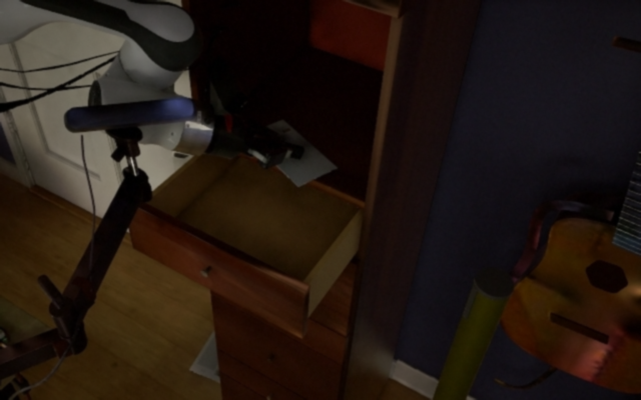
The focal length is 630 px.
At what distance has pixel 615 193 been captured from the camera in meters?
1.26

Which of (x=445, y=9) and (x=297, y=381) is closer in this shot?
(x=445, y=9)

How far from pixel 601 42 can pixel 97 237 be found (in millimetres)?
887

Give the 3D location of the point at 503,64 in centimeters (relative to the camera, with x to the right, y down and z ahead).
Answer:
(35.2, -26.1, 121.4)

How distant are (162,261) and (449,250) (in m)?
0.78

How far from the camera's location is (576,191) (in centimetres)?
129.9

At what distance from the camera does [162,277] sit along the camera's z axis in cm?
230.4

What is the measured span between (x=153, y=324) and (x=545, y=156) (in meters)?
1.44

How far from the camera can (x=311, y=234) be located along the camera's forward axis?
1.15 m

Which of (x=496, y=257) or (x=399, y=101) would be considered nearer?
(x=399, y=101)

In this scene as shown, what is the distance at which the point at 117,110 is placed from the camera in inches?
33.01

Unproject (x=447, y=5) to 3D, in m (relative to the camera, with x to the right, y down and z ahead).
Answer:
(0.192, -0.295, 0.954)

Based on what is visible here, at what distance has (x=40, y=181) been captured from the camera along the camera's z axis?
2565mm

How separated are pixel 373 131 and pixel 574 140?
0.40m

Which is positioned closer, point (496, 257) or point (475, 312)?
point (475, 312)

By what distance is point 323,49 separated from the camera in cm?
137.8

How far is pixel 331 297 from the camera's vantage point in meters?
1.22
